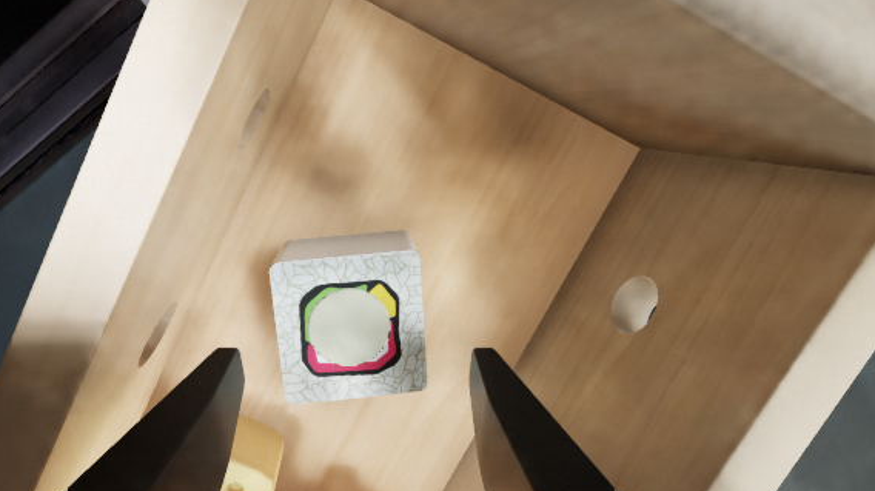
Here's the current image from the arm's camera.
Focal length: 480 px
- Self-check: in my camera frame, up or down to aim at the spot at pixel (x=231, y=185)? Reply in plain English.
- Going by the hand-eye camera, the hand must shift toward the spot at pixel (x=231, y=185) up.
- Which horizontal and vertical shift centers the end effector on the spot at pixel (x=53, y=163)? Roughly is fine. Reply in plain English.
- Relative to where the gripper currently aims, the spot at pixel (x=53, y=163) lies 9 centimeters left and 2 centimeters up.
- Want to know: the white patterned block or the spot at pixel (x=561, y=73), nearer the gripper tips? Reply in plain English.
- Weighing the white patterned block against the spot at pixel (x=561, y=73), the one closer to the hand is the white patterned block.
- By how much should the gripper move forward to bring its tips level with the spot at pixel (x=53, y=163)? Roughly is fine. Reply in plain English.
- Ignoring sideways offset, the spot at pixel (x=53, y=163) is ahead of the fingertips along the approach axis by 6 centimeters.
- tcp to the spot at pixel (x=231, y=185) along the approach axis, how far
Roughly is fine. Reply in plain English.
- To be level with the spot at pixel (x=231, y=185), the gripper must still advance 3 centimeters.
